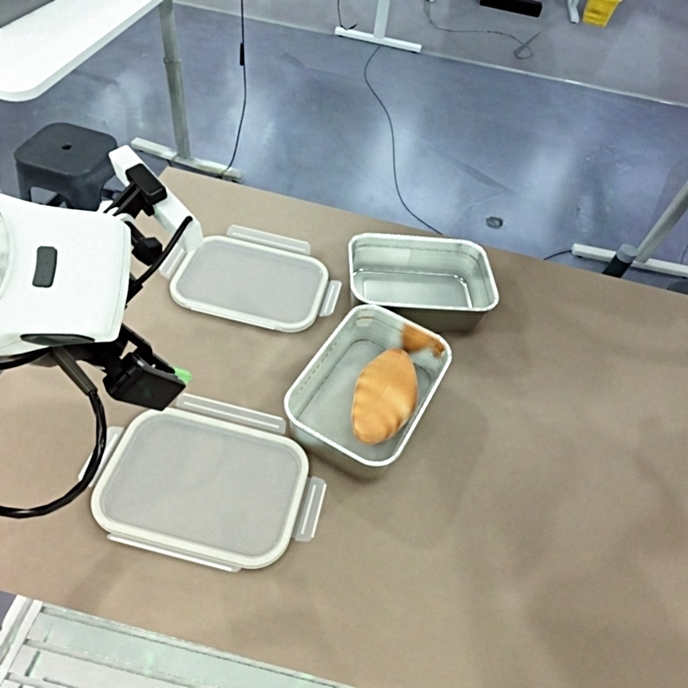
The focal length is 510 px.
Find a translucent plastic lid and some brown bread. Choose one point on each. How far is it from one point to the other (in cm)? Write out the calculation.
Translucent plastic lid: pixel (171, 499), depth ~ 48.9 cm
Brown bread: pixel (391, 399), depth ~ 54.5 cm
Difference across the image ~ 23.2 cm
Depth difference = 54.5 - 48.9 = 5.6 cm
Straight-line distance = sqrt(difference across the image**2 + depth difference**2) = sqrt(23.2**2 + 5.6**2) = 23.9 cm
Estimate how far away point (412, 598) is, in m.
0.472
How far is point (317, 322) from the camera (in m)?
0.660
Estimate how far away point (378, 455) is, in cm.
55.5
